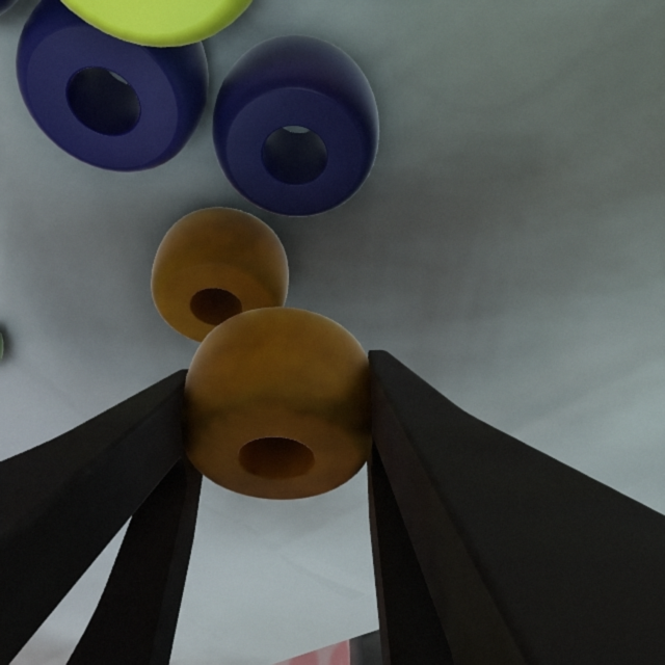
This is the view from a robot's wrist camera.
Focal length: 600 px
Q1. Out of the orange bead near (x=215, y=242) and the dark blue bead near (x=301, y=82), which is closer in?
A1. The dark blue bead.

Q2. Estimate the distance between the camera and pixel (x=434, y=658). [millimetres]
A2. 70 mm.

Q3. What's farther from the viewpoint: pixel (x=216, y=148) or pixel (x=259, y=242)?
A3. Pixel (x=259, y=242).

